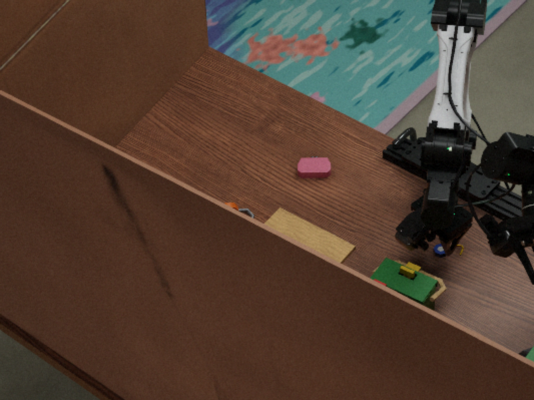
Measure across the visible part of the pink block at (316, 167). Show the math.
Real span ≈ 6.6 cm
Opposite edges: (297, 167), (330, 167)
Span in the image = 330 − 297 = 33 px
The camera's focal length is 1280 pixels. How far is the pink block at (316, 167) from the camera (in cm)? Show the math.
Distance from the camera = focal length × real span / span in the image = 1280 × 6.6 / 33 = 256.0 cm
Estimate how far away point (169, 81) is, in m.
2.79
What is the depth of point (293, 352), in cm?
165.3
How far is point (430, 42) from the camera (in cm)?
401.3
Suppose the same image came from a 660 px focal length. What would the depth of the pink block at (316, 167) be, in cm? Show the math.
Distance from the camera = focal length × real span / span in the image = 660 × 6.6 / 33 = 132.0 cm
